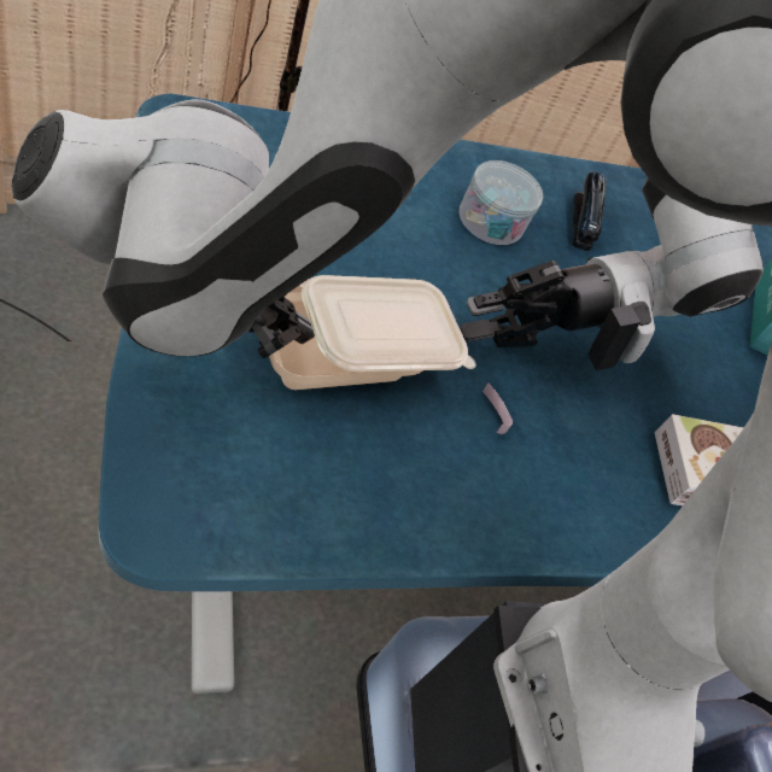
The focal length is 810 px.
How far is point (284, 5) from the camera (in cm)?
155.4
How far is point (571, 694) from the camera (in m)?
0.690
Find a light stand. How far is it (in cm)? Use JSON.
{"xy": [292, 82], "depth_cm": 137.2}
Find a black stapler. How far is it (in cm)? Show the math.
Location: (588, 204)
Opposite edges: (587, 250), (590, 172)
Apparent size = √((590 − 587)² + (250 − 172)²) = 78 px
True size ≈ 12.1 cm
Distance = focal length × true size / apparent size = 810 × 12.1 / 78 = 125.7 cm
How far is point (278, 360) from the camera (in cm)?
85.4
